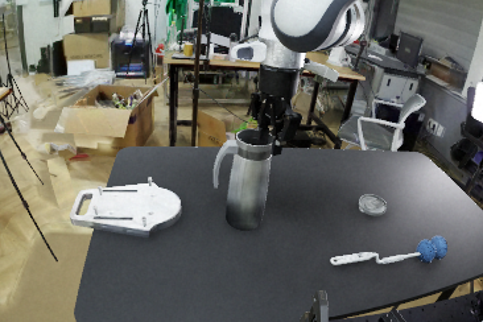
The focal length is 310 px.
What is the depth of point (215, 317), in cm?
52.8
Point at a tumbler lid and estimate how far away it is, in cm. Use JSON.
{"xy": [368, 199], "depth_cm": 87.7}
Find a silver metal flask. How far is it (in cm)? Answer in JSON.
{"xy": [248, 176], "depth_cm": 65.5}
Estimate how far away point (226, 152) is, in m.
0.648
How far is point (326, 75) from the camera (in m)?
0.528
